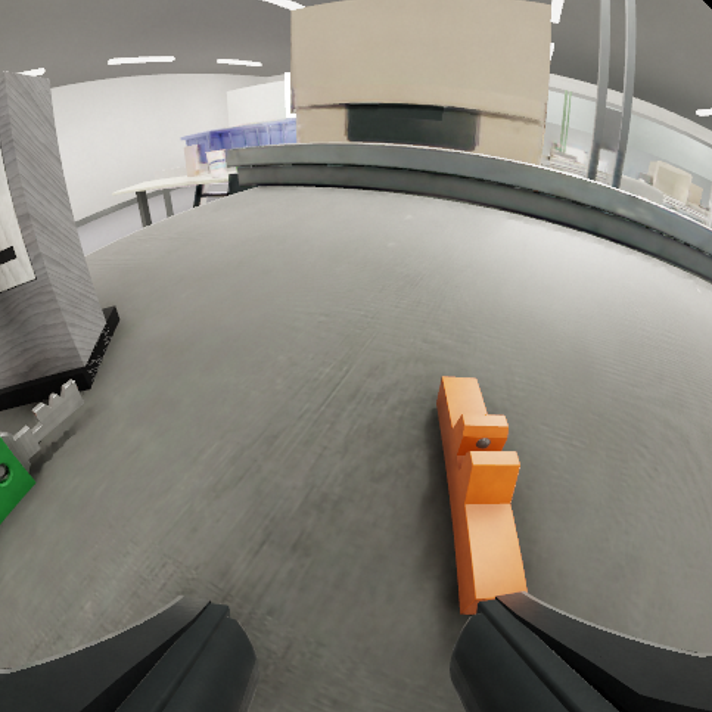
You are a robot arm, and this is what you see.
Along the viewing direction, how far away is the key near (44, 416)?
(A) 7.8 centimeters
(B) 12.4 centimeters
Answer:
B
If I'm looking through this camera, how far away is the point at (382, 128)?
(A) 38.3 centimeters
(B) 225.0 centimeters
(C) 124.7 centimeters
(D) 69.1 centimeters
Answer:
D
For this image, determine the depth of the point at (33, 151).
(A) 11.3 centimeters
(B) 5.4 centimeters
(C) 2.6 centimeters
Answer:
A
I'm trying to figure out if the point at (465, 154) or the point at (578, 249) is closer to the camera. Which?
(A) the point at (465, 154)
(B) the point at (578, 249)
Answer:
B
